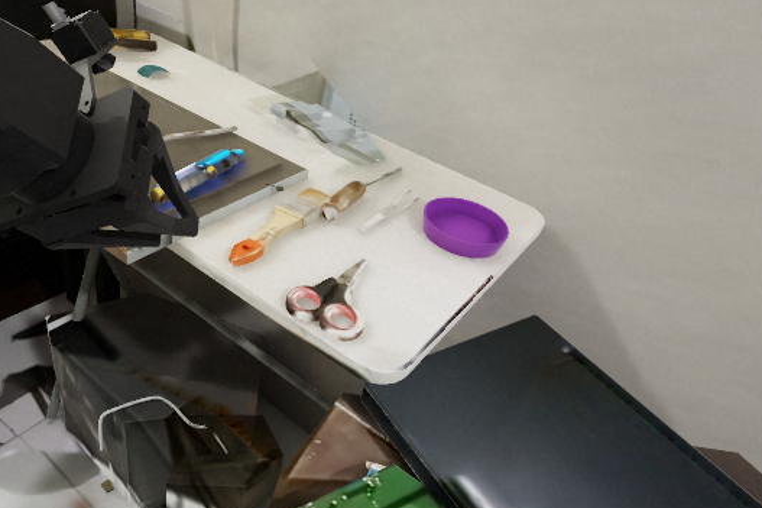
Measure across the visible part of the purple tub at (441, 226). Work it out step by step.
Real size ≈ 9.7 cm
Opposite edges: (423, 214), (505, 241)
Size in the image = √((505 − 423)² + (241 − 214)²) = 86 px
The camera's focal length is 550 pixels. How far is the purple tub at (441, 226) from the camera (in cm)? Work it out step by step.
Depth = focal length × real size / size in the image = 550 × 9.7 / 86 = 62.0 cm
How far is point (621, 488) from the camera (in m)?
0.46
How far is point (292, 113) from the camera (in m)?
0.75
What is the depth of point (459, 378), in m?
0.53
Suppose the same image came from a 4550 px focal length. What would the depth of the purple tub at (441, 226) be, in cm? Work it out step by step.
Depth = focal length × real size / size in the image = 4550 × 9.7 / 86 = 513.2 cm
